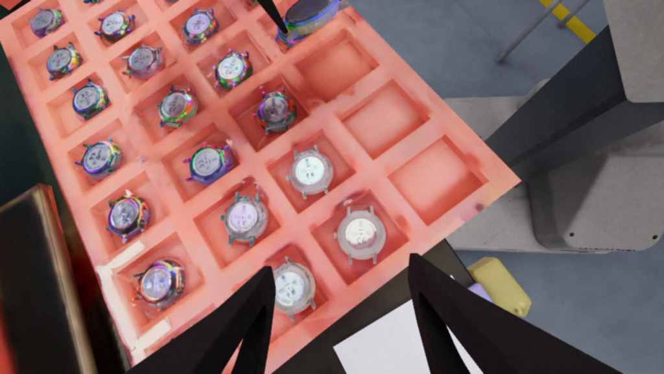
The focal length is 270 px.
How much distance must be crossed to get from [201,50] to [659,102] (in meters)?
0.600

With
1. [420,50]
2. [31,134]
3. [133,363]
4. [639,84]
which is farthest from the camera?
[420,50]

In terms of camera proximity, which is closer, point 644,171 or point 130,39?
point 130,39

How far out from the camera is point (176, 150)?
282 mm

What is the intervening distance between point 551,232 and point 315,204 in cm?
76.5

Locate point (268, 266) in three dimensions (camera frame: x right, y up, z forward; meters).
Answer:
(-0.025, -0.032, 0.108)

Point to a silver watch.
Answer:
(130, 213)

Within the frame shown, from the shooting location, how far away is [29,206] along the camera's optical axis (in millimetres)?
315

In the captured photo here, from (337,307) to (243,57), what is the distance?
0.894 ft

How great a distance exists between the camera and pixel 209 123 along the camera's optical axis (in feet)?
0.923

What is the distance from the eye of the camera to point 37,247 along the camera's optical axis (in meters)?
0.302

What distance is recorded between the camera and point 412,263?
0.105 m

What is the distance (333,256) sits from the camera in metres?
0.245

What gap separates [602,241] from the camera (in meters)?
0.667

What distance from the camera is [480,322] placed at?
0.197 ft

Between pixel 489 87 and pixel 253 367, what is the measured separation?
1.378 meters

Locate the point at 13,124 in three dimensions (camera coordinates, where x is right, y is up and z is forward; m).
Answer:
(-0.497, 0.097, 0.423)
